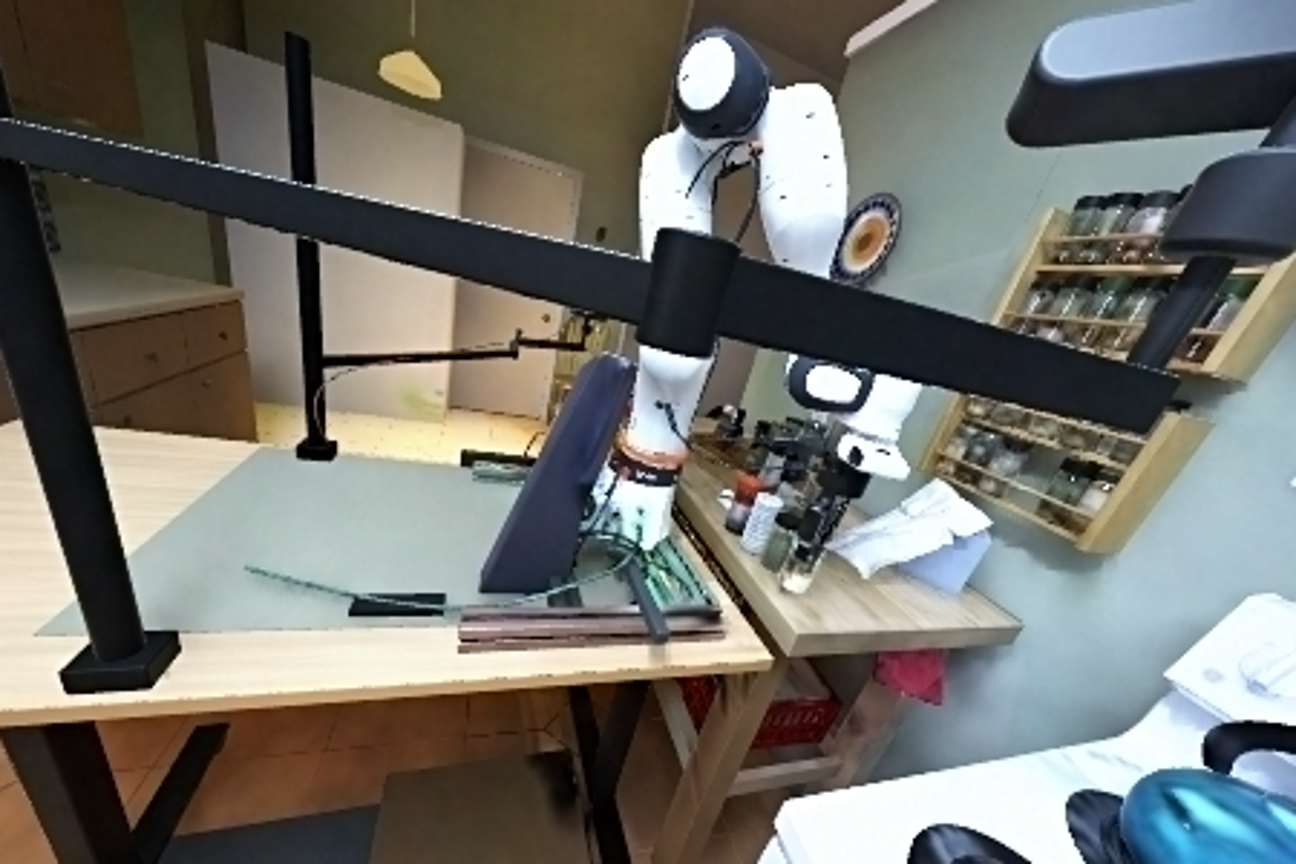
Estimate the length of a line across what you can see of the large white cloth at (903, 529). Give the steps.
Physical size ≈ 26.3 cm
Opposite edges: (844, 556), (966, 501)
Apparent size = √((966 − 844)² + (556 − 501)²) = 134 px
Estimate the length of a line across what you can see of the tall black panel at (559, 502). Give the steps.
Physical size ≈ 37.5 cm
Opposite edges: (515, 592), (629, 360)
Apparent size = √((629 − 515)² + (592 − 360)²) = 258 px
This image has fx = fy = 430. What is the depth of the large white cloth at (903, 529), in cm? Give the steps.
Distance from the camera = focal length × physical size ÷ apparent size = 430 × 26.3 ÷ 134 = 84.4 cm
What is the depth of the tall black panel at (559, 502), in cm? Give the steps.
Distance from the camera = focal length × physical size ÷ apparent size = 430 × 37.5 ÷ 258 = 62.5 cm
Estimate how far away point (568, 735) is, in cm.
138.2
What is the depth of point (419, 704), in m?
1.37
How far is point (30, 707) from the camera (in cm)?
37.9
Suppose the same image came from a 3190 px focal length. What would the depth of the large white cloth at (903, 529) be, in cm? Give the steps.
Distance from the camera = focal length × physical size ÷ apparent size = 3190 × 26.3 ÷ 134 = 626.1 cm
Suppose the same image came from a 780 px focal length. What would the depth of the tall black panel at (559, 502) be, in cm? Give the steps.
Distance from the camera = focal length × physical size ÷ apparent size = 780 × 37.5 ÷ 258 = 113.4 cm
